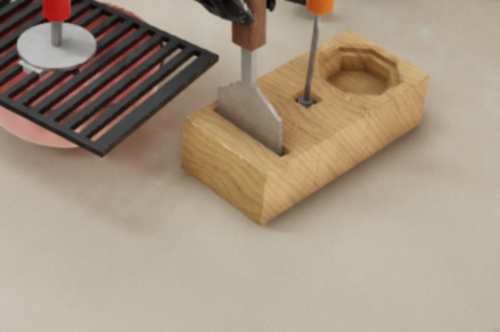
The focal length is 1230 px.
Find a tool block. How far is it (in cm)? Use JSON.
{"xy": [363, 116], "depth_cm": 79.1}
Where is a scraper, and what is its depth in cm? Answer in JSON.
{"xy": [248, 110], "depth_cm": 76.3}
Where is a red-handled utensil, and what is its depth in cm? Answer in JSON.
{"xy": [79, 43], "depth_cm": 80.3}
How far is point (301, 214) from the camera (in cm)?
77.2
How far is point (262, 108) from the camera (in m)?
0.75
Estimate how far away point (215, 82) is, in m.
0.88
